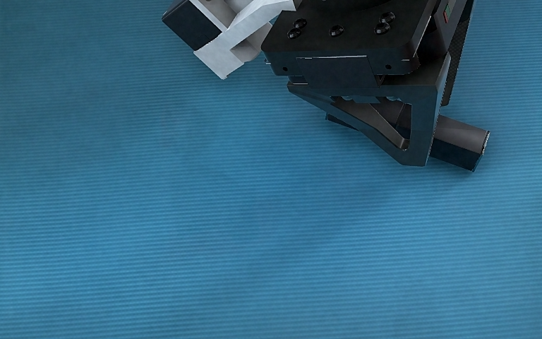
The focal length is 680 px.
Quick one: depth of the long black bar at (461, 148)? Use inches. 13.3
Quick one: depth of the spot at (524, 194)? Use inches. 13.5
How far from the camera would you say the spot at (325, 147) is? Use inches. 14.0
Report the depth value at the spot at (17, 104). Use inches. 14.3
